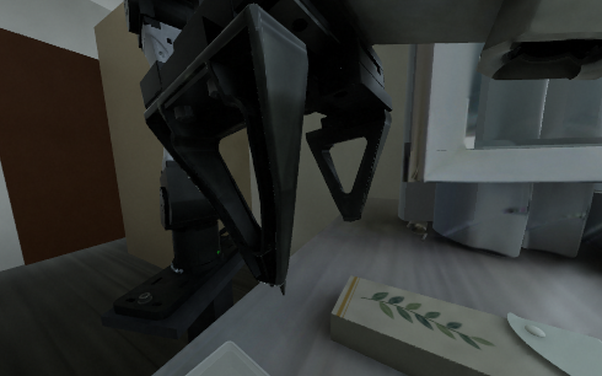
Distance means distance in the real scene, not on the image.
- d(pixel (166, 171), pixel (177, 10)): 22.8 centimetres.
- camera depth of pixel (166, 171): 22.4 centimetres.
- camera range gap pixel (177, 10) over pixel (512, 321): 9.8 centimetres.
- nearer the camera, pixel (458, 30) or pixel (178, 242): Pixel (458, 30).
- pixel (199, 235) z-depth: 26.5 centimetres.
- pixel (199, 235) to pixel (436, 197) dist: 49.4 centimetres.
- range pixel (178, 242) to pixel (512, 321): 36.2 centimetres.
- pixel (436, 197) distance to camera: 45.8 centimetres.
